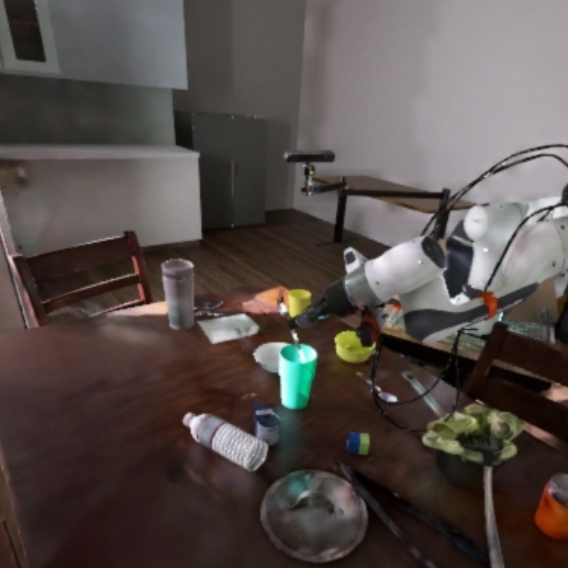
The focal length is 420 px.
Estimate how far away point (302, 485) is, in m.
0.811
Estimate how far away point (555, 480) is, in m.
0.743
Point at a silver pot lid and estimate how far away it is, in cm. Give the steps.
Location: (312, 505)
Opposite edges: (260, 515), (368, 515)
Span in pixels = 368 - 260 = 108 px
Actual span ~ 19.4 cm
Distance = focal length * actual span / span in pixels = 420 * 19.4 / 108 = 75.4 cm
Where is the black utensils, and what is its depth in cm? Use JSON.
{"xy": [365, 480], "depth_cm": 83.0}
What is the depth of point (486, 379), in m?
1.115
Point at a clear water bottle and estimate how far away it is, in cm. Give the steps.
Location: (205, 426)
Opposite edges: (190, 419), (264, 460)
Span in pixels = sqrt((264 - 190)**2 + (460 - 419)**2) = 85 px
Actual span ~ 18.1 cm
Distance = focal length * actual span / span in pixels = 420 * 18.1 / 85 = 89.4 cm
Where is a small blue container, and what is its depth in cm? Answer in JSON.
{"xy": [267, 429], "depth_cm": 88.1}
